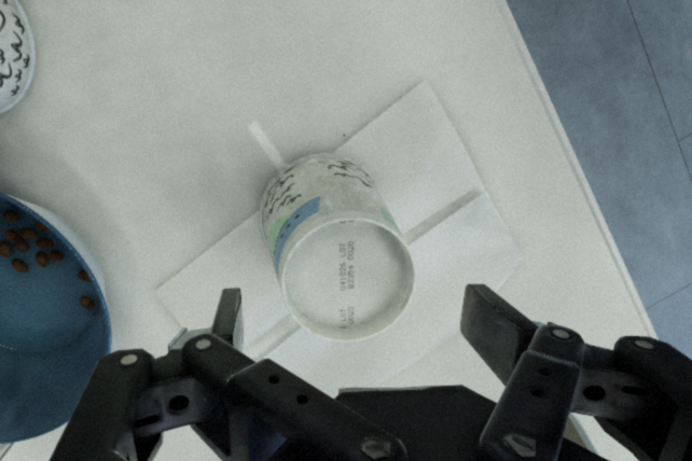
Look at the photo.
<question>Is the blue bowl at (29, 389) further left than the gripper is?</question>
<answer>Yes.</answer>
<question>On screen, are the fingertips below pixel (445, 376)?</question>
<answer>No.</answer>
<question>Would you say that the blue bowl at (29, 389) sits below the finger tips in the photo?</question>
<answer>Yes.</answer>
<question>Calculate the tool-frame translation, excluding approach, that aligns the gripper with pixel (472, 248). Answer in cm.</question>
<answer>11.3 cm right and 2.4 cm down.</answer>
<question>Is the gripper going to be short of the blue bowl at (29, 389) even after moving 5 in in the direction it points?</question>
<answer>No.</answer>
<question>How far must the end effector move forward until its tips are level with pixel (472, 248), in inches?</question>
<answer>4.9 in.</answer>
